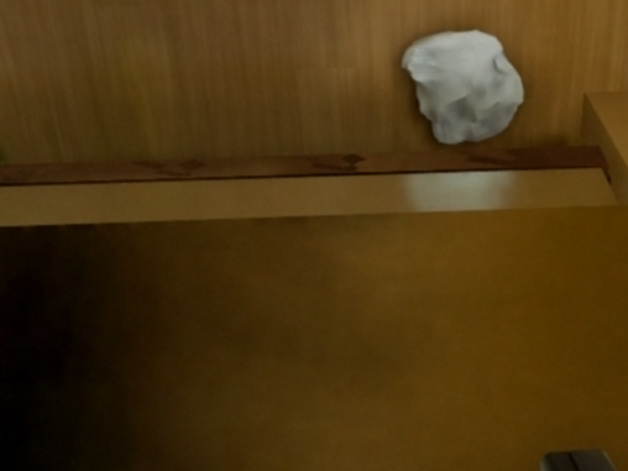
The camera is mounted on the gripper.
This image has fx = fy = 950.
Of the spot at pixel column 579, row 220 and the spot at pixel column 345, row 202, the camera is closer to the spot at pixel column 579, row 220.
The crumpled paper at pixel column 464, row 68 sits 90.5 cm from the camera.
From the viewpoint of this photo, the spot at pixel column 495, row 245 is 26.4 cm away.
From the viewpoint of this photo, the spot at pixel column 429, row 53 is 92.0 cm away.
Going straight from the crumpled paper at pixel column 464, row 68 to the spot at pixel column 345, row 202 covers 20.5 cm.
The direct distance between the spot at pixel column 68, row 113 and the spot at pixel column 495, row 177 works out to 45.2 cm.
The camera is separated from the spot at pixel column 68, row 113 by 100.0 cm.
